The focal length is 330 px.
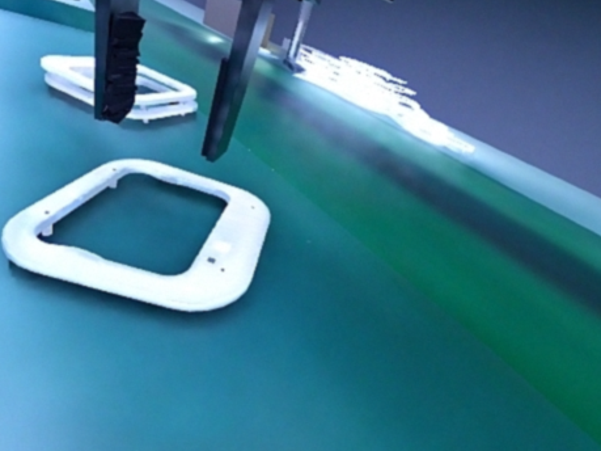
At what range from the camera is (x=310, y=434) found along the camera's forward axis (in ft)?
0.353

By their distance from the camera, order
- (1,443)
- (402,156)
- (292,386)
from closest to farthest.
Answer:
(1,443) → (292,386) → (402,156)

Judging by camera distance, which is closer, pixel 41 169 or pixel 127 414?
pixel 127 414

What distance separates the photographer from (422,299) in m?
0.182

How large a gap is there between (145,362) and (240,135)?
0.230m

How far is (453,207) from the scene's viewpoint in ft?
1.079

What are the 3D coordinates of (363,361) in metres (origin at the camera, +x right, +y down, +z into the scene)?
(0.026, 0.054, 0.136)

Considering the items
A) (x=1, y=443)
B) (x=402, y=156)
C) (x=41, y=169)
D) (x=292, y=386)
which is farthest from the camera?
(x=402, y=156)

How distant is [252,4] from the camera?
12.3cm

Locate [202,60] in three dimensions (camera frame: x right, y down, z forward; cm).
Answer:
(-16.2, -27.9, 54.0)

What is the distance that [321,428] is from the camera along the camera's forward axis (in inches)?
4.33

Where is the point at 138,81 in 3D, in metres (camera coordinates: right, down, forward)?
(-0.152, -0.137, 0.309)

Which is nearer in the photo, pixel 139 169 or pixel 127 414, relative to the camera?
pixel 127 414

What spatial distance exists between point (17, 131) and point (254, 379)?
19.5 cm

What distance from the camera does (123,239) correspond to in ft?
0.493

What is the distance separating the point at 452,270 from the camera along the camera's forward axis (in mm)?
219

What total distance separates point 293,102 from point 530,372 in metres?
0.448

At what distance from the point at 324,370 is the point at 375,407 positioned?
2.1cm

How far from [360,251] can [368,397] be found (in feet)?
0.306

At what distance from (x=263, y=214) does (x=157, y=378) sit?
3.71 inches

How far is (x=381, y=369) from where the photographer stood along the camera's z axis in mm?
136

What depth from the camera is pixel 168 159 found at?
22.2 cm
